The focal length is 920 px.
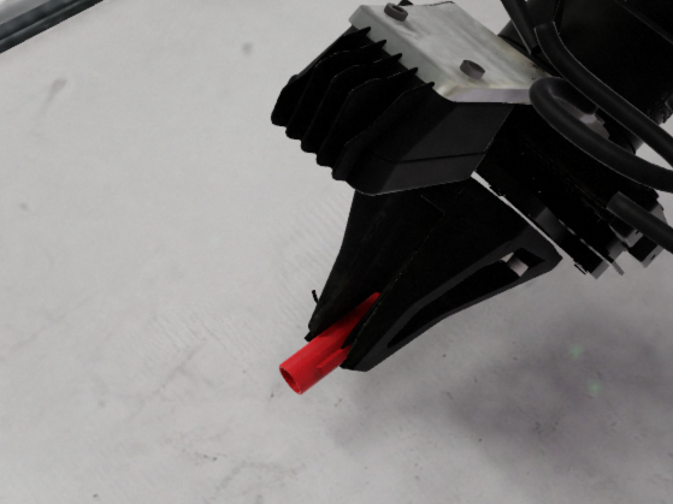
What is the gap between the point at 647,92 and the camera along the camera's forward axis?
26.7cm

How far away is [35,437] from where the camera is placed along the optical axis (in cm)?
32.2

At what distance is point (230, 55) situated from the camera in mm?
423

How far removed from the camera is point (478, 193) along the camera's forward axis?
0.26m

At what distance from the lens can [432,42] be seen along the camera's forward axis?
0.22m

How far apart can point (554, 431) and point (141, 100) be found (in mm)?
224

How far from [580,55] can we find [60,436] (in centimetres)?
21.3

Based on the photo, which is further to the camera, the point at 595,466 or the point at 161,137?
the point at 161,137

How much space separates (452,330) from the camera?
346 mm

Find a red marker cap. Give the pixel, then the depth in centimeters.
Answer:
(328,360), 29.7 centimeters

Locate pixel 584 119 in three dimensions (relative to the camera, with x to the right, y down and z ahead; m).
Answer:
(0.066, -0.035, 0.244)

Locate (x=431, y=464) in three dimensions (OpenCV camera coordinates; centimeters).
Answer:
(3.3, 7.4, 31.7)

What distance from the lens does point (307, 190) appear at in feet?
1.25

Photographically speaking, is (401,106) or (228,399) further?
(228,399)

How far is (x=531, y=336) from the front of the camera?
13.58 inches

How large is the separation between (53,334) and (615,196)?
227 millimetres

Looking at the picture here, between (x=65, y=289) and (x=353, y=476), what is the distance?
13.2 centimetres

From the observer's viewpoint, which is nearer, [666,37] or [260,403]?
[666,37]
